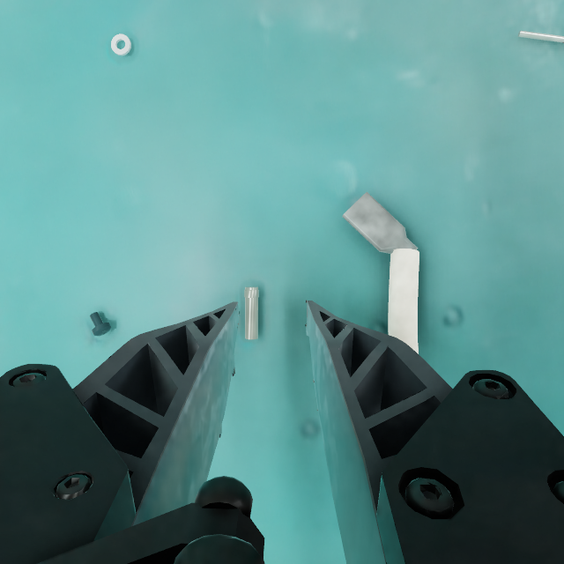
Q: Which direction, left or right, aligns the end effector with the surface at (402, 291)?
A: Right
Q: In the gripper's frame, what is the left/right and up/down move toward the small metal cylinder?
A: Left by 0.9 cm, down by 1.2 cm
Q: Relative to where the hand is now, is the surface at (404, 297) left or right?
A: Right
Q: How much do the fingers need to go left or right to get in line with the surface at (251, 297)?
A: Left by 0.8 cm
